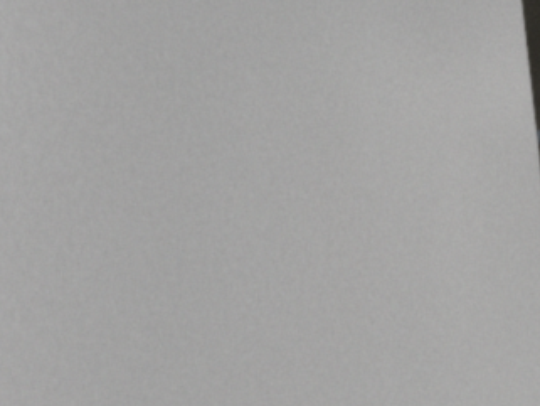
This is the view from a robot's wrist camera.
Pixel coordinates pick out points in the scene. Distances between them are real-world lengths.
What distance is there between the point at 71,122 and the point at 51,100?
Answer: 0.8 cm
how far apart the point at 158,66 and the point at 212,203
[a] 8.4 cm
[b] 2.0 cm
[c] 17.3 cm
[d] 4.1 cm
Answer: d
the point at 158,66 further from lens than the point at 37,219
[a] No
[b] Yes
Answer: b
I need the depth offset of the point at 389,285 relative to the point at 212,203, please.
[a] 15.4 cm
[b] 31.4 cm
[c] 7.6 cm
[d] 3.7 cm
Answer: c
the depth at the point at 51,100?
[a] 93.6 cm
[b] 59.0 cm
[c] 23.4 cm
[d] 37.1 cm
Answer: d
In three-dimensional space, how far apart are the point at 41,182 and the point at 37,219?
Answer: 1.0 cm
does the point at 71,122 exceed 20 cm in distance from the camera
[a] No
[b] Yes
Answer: b
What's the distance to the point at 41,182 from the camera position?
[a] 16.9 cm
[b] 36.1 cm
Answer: b
